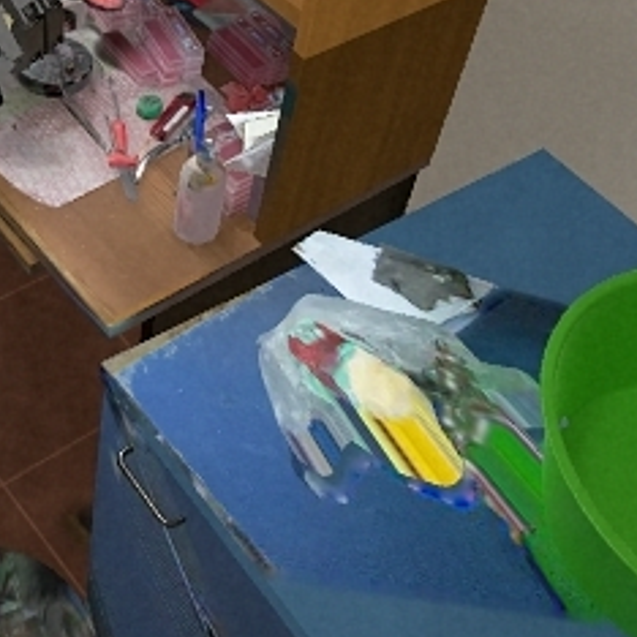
[request] depth of the plastic liquid bottle at (197, 208)
No need to be exact.
[reply] 45in
[request] What's the camera's distance to the point at (181, 216)? No need to be exact.
[reply] 46in
[request] I need to know if the point at (112, 123) is closer than 25in to the camera.
[reply] No
[request] What's the camera depth reading for the point at (230, 219)? No need to be exact.
[reply] 48in
[request] Distance of the point at (240, 197) from the lens? No need to be exact.
[reply] 47in
